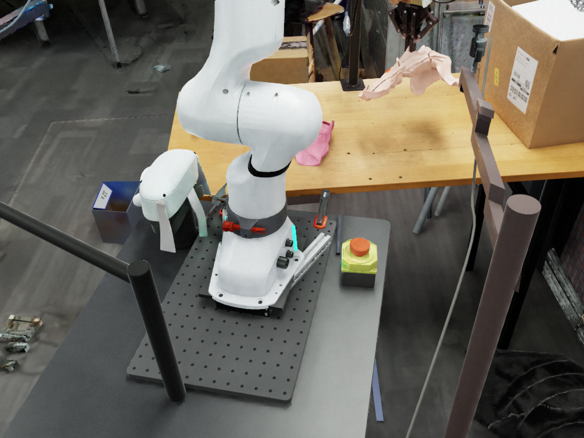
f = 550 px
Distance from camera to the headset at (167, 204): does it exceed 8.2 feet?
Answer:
No.
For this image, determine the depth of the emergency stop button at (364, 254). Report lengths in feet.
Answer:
About 3.6 feet.
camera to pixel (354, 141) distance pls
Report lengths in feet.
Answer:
About 5.2 feet.
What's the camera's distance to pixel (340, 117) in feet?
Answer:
About 5.6 feet.
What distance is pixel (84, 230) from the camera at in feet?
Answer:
About 8.9 feet.
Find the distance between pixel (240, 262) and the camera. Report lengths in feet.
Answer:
About 3.4 feet.
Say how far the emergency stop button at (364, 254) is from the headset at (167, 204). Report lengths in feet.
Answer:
About 1.3 feet.
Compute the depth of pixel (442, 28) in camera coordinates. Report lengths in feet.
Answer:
About 7.4 feet.
